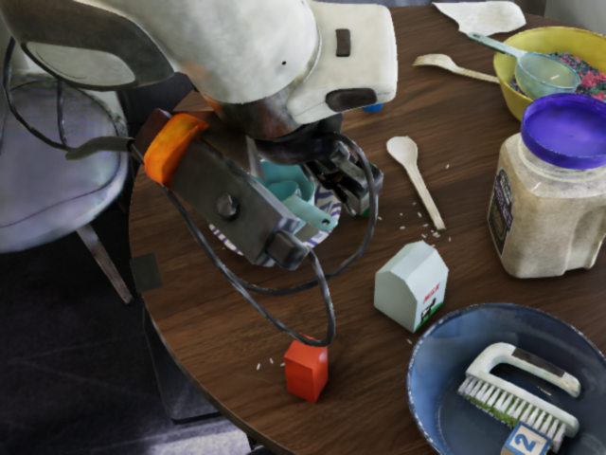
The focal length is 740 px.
**ok so the white paper towel at [472, 22] and the red block at [312, 373], which one is further away from the camera in this shot**
The white paper towel.

**ok so the dish brush at [525, 408] and the beige fork at [441, 62], which one is further away from the camera in this shot**
The beige fork.

**ok so the purple lid at [575, 119] and point [45, 211], which one is further away from the camera in this shot**
Point [45, 211].

**ok so point [379, 88] and point [579, 424], which one is further away from the camera in this shot**
Point [579, 424].

**ok so point [94, 416] and point [410, 249], which one is further away from the camera in this shot**
Point [94, 416].

